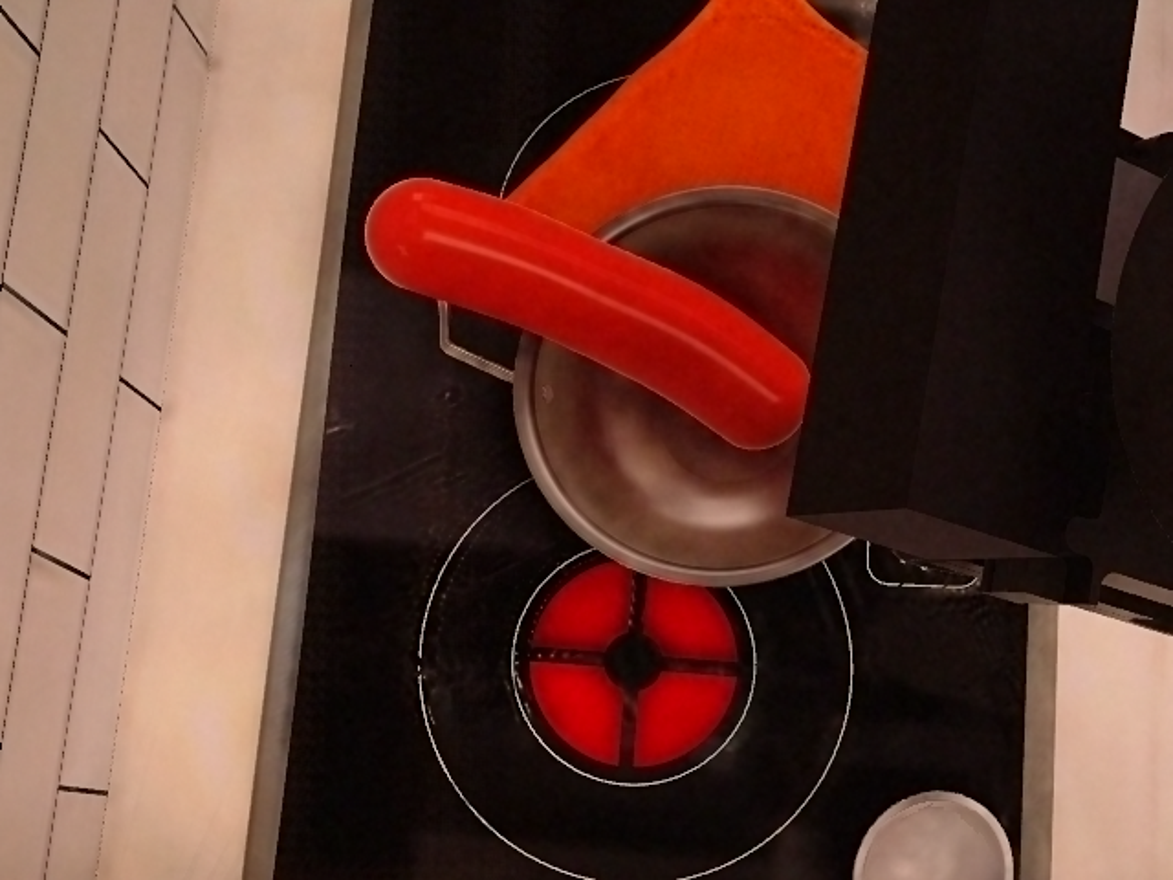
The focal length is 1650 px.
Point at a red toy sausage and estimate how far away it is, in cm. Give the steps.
Pixel: (431, 226)
Endpoints: (570, 349), (618, 247)
Apparent span = √((618 - 570)² + (349 - 247)²) = 113 px
Real span ≈ 2.6 cm
Depth = focal length · real span / apparent span = 1650 · 2.6 / 113 = 38.0 cm
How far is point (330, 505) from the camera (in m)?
0.42
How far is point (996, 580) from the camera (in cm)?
26.1
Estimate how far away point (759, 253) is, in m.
0.41
